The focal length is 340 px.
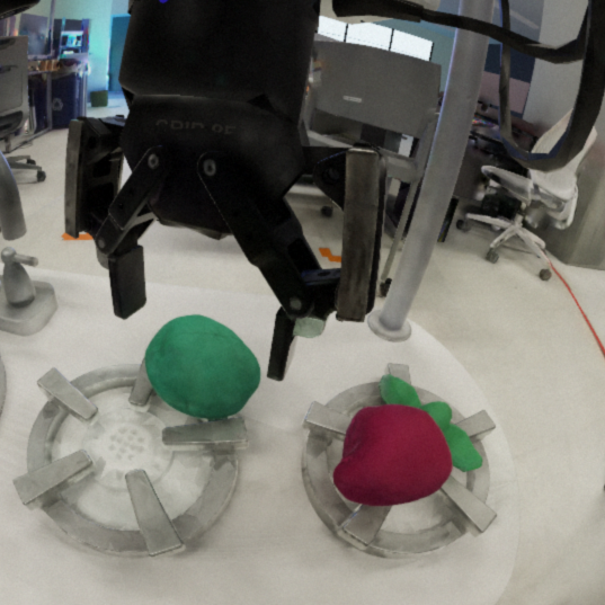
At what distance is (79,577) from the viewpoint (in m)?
0.11

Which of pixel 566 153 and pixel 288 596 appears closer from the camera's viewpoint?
pixel 566 153

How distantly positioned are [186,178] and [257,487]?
169mm

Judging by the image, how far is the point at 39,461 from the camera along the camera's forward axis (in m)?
0.14

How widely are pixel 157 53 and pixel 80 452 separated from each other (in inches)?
7.36

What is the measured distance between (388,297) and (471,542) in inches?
8.32

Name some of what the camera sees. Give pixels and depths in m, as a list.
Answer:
- light gray office chair (527, 190): 1.377 m
- tap knob (15, 284): 0.205 m
- pink plush beet (383, 441): 0.137 m

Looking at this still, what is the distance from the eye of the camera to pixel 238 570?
0.447 ft

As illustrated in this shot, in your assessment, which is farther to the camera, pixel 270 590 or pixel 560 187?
pixel 560 187

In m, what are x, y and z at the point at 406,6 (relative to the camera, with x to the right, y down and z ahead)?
(0.035, -0.091, 0.074)

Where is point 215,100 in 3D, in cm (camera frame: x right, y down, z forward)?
(-2.9, -6.7, 9.7)

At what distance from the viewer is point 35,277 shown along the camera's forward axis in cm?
27.1

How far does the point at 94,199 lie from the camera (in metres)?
0.15

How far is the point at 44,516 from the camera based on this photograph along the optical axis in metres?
0.12

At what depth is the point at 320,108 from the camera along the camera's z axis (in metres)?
1.05

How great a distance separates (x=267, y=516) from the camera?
0.541 feet

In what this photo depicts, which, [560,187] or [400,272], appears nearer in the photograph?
[400,272]

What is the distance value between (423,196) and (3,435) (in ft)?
1.13
